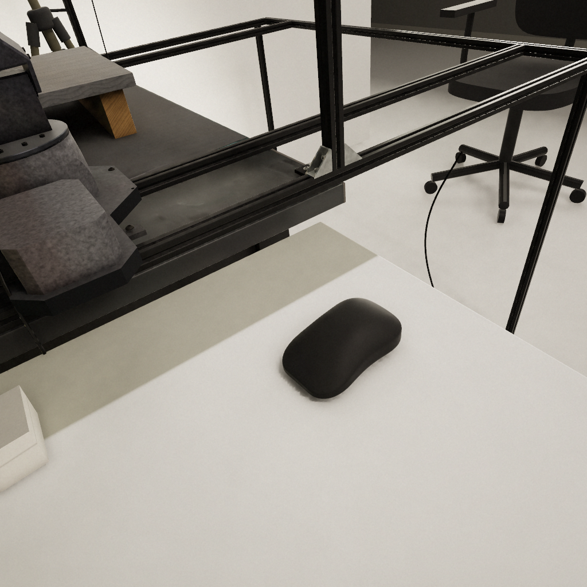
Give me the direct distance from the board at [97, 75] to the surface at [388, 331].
68.4 centimetres
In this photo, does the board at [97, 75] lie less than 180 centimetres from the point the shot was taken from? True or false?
true
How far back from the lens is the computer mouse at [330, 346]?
31.8 centimetres
